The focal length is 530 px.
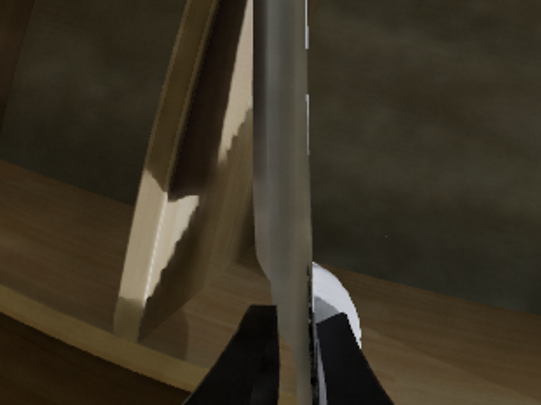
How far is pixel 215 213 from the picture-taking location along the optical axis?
0.353 metres

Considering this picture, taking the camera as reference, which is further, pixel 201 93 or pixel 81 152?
pixel 81 152

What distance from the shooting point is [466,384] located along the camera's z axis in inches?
11.80

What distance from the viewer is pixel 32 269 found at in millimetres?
310

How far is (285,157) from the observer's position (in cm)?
18.9

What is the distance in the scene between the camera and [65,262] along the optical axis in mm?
342

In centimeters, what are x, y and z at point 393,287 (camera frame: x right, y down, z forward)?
(12.1, 8.5, 51.2)

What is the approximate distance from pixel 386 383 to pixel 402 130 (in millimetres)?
429

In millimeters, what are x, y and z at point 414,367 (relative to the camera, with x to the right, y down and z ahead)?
(88, 106, 315)

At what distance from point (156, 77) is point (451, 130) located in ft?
1.301

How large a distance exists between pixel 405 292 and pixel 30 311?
0.351m

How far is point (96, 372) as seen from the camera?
342 millimetres

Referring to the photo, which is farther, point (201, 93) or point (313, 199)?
point (313, 199)

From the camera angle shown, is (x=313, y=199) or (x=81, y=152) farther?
(x=81, y=152)

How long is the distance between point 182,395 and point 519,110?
1.653 ft

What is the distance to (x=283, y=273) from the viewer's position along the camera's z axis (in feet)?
0.661

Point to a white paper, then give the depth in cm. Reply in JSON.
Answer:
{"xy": [285, 109], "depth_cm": 18.5}

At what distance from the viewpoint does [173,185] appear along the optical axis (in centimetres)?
25.4
